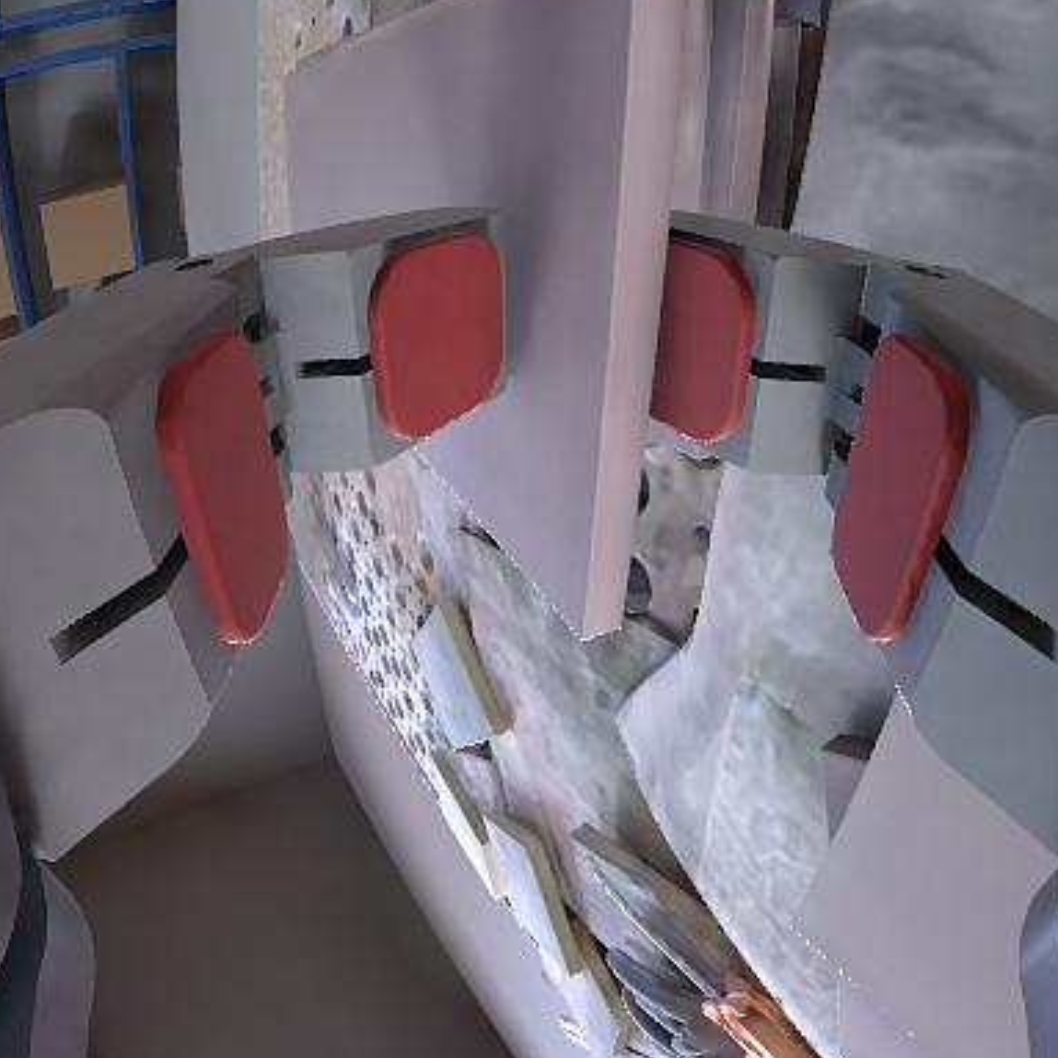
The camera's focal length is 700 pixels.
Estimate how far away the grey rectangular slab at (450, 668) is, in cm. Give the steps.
Physical size ≈ 9.9 cm
Opposite edges: (428, 616), (480, 740)
Size in pixels = √((480 − 428)² + (740 − 616)²) = 134 px
Depth = focal length × physical size / size in pixels = 700 × 9.9 / 134 = 51.7 cm
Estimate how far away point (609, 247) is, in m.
0.094
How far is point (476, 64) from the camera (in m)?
0.109
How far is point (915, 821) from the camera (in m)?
0.126
